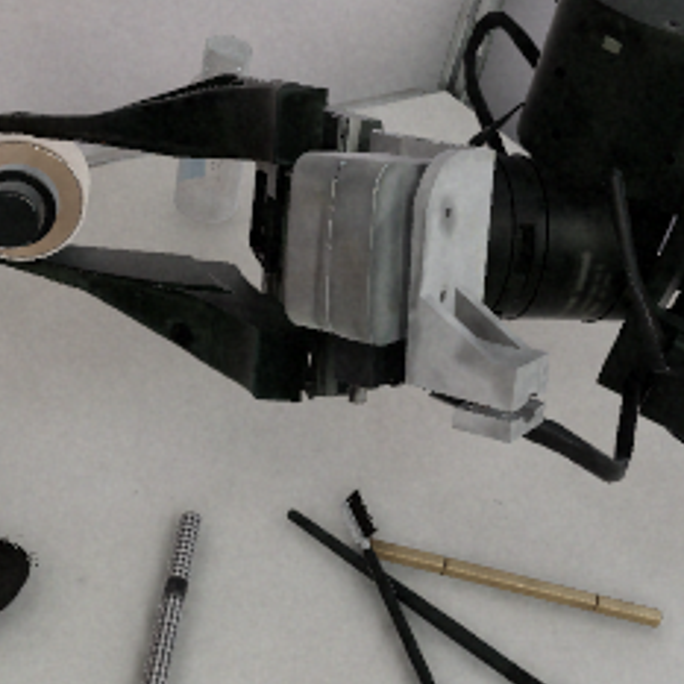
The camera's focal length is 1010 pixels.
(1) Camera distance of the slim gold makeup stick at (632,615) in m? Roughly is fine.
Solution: 0.49
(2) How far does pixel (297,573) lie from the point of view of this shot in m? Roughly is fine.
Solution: 0.48
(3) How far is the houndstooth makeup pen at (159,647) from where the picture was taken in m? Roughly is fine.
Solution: 0.44
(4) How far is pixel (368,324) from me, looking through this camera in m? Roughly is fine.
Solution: 0.22
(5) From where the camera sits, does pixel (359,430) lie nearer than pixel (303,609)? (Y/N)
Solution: N
